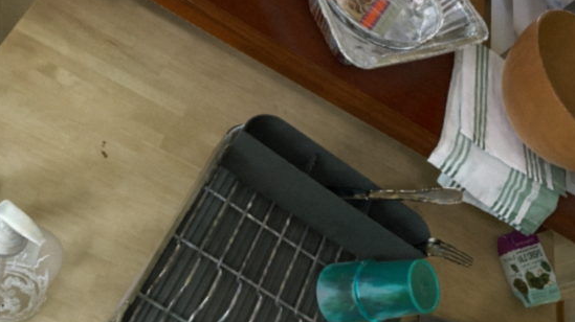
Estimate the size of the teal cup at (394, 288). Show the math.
True size ≈ 15.5 cm
Opposite edges: (317, 297), (438, 284)
Apparent size = √((438 − 317)² + (297 − 284)²) = 122 px
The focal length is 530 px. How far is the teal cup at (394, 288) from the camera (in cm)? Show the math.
Depth = focal length × true size ÷ apparent size = 530 × 15.5 ÷ 122 = 67.3 cm
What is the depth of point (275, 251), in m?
0.73
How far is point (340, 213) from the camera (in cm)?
70.9
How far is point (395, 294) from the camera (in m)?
0.63
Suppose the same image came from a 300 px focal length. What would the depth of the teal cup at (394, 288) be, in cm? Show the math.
Depth = focal length × true size ÷ apparent size = 300 × 15.5 ÷ 122 = 38.1 cm
